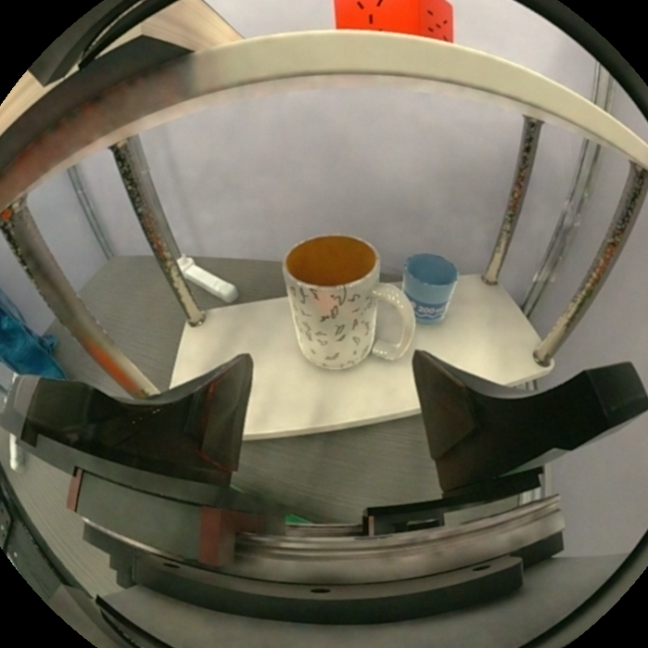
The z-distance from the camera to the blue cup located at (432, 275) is 34.5 cm.
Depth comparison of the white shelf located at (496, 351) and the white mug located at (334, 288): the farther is the white shelf.
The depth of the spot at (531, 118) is 18.7 cm.
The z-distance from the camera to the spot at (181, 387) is 9.2 cm.
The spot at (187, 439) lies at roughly 8.3 cm from the camera.
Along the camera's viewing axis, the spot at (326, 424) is 26.1 cm out.
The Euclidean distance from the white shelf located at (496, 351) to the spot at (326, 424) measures 22.8 cm.
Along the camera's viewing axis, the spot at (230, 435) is 11.4 cm out.
